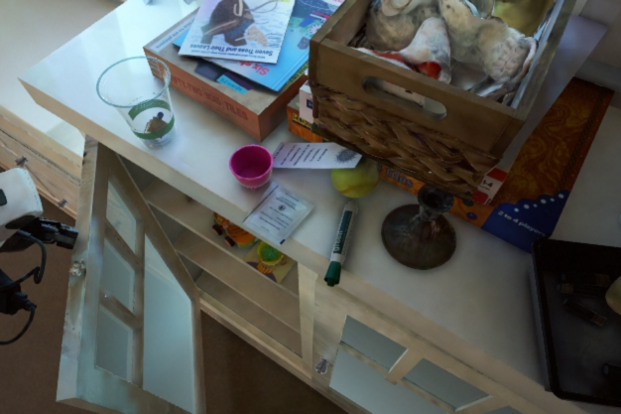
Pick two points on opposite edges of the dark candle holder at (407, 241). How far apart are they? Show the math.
Real size: about 9.1 cm
Edges: (381, 227), (453, 227)
Size in pixels = 453 - 381 = 72 px
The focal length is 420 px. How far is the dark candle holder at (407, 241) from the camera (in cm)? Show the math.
Distance from the camera = focal length * real size / size in pixels = 420 * 9.1 / 72 = 53.1 cm
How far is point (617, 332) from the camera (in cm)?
47.2
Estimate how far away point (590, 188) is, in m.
0.576
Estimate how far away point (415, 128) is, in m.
0.394
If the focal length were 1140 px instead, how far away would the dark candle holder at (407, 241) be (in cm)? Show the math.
Distance from the camera = focal length * real size / size in pixels = 1140 * 9.1 / 72 = 144.1 cm
